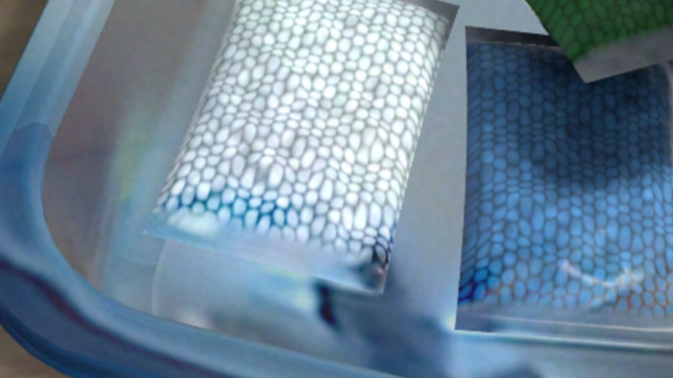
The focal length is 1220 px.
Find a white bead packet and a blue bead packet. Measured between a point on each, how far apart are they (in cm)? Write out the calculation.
White bead packet: at (263, 181), depth: about 22.7 cm
Blue bead packet: at (538, 261), depth: about 22.8 cm
Gap across the image: about 5.3 cm
Depth gap = 22.8 - 22.7 = 0.1 cm
Straight-line distance = sqrt(gap across the image^2 + depth gap^2) = sqrt(5.3^2 + 0.1^2) = 5.3 cm
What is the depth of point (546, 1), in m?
0.24
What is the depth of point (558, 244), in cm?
22.9
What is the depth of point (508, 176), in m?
0.24
